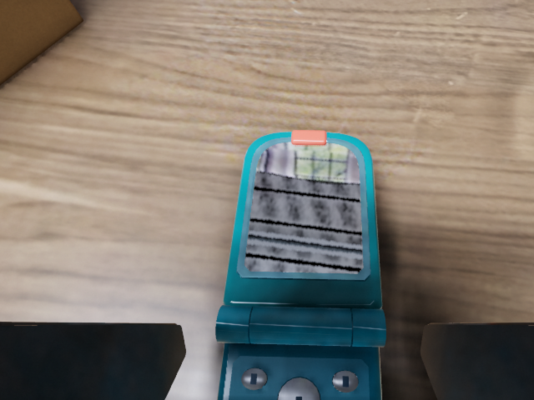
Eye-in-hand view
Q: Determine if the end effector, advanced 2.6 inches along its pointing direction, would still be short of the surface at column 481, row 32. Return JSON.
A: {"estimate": true}
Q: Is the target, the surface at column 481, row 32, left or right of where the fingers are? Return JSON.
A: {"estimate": "right"}
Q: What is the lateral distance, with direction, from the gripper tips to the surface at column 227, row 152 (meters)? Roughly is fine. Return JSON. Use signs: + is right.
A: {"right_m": -0.04}
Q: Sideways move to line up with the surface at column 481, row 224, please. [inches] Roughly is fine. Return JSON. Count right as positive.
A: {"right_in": 3}
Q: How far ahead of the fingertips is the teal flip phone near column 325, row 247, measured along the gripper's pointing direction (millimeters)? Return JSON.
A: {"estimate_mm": 18}
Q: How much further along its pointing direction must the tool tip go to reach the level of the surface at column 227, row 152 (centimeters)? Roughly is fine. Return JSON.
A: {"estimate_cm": 7}
